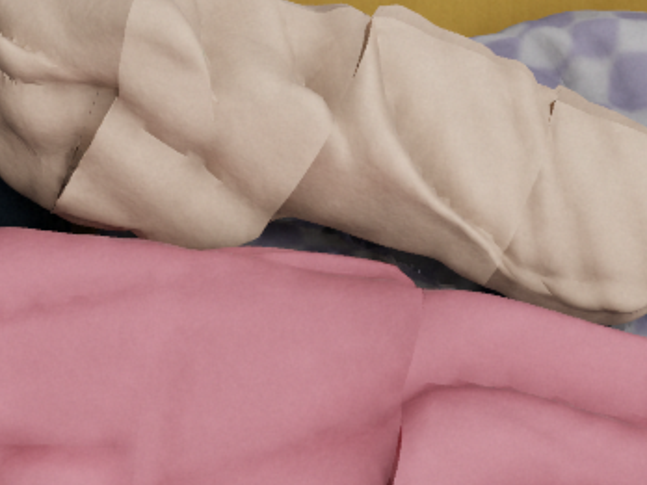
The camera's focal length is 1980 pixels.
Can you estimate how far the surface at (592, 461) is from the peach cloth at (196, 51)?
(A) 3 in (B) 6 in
(B) 6 in
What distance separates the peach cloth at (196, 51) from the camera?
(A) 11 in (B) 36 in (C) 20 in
(C) 20 in
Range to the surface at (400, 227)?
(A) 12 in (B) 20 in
(B) 20 in
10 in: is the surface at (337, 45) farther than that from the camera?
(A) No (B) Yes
(B) Yes
